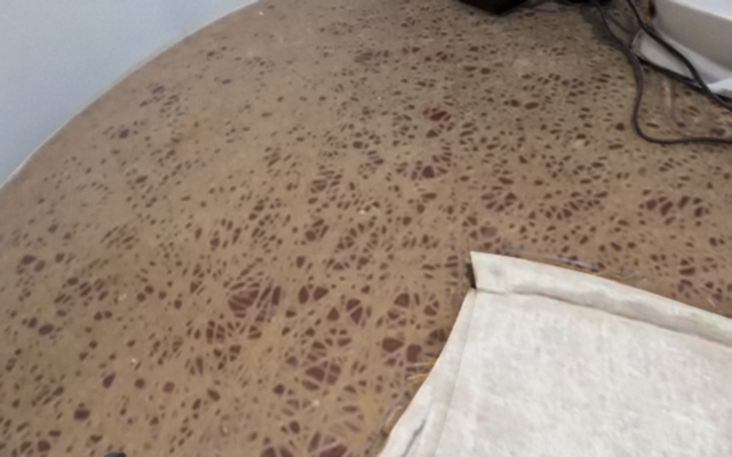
What depth would a depth sensor at the camera report for the black power cord near column 637, row 64 in cm? Round it. Use a full sentence. Answer: The distance from the camera to the black power cord near column 637, row 64 comes out to 37cm.
am i right that the surface at column 142, row 179 is further from camera than the surface at column 546, row 299 Answer: Yes
Okay, the surface at column 459, row 190 versus the surface at column 151, row 385: which one's closer to the camera? Use a full sentence. Answer: Between the surface at column 459, row 190 and the surface at column 151, row 385, the one more in the foreground is the surface at column 151, row 385.
closest to cam between the surface at column 597, row 319 and the surface at column 519, row 147? Use a full sentence. Answer: The nearer to the camera, of the surface at column 597, row 319 and the surface at column 519, row 147, is the surface at column 597, row 319.
Find the depth of the surface at column 501, row 63. In cm, please. Round it. Use a full sentence. Answer: From the look of it, the surface at column 501, row 63 is 41cm from the camera.
